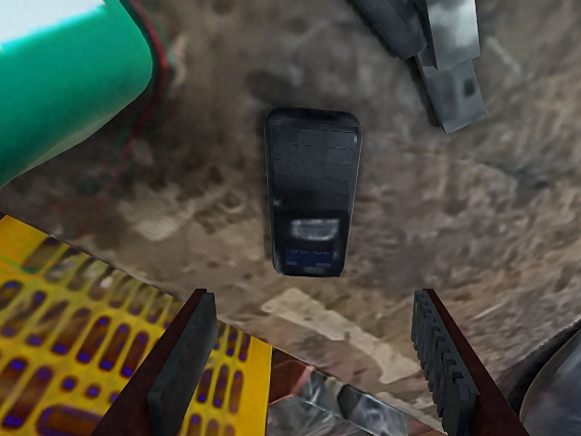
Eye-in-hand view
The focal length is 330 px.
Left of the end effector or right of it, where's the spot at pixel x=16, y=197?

Left, I think.

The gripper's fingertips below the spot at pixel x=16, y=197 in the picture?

Yes.

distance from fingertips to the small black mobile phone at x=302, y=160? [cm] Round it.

Something like 8 cm.

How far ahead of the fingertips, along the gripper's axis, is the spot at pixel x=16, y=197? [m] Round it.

Approximately 0.08 m.

